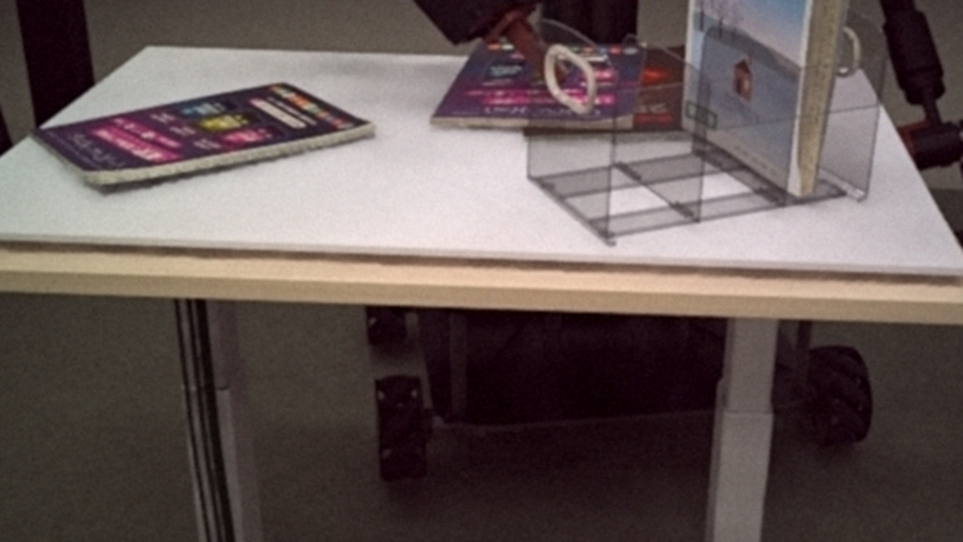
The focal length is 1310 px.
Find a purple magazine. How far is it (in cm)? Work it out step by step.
Pixel: (281, 111)
Edge pixels: (59, 159), (336, 107)
Span in pixels = sqrt((336 - 59)^2 + (159 - 107)^2) = 282 px
Real span ≈ 25.8 cm
Distance from the camera = focal length * real span / span in pixels = 1310 * 25.8 / 282 = 119.9 cm
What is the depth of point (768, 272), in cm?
97.2
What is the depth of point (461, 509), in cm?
182.1
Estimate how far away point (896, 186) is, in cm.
109.0
